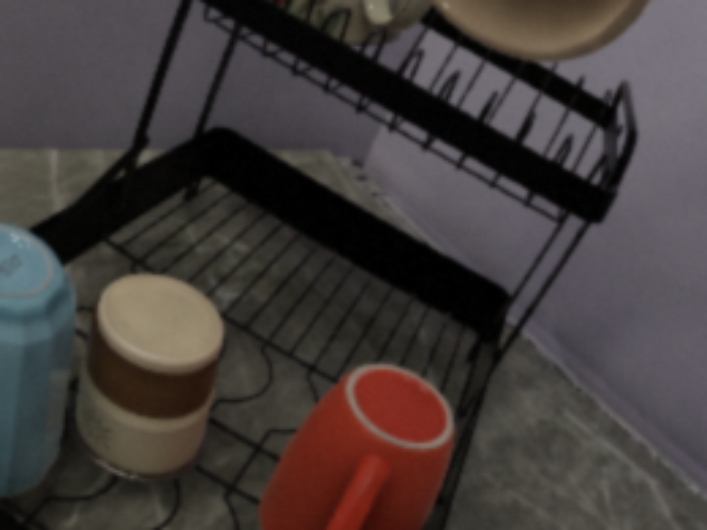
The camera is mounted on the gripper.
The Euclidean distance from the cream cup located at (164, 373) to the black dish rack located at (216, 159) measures 0.331 meters.
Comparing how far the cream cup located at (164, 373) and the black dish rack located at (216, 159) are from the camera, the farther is the black dish rack.
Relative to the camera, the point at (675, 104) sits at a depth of 0.637 meters.
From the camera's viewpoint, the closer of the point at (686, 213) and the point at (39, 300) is the point at (39, 300).
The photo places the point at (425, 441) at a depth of 0.347 meters.
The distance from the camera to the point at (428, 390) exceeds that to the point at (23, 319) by 0.079 meters.
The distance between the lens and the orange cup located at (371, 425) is 0.342 meters.
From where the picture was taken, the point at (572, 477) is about 0.563 meters away.
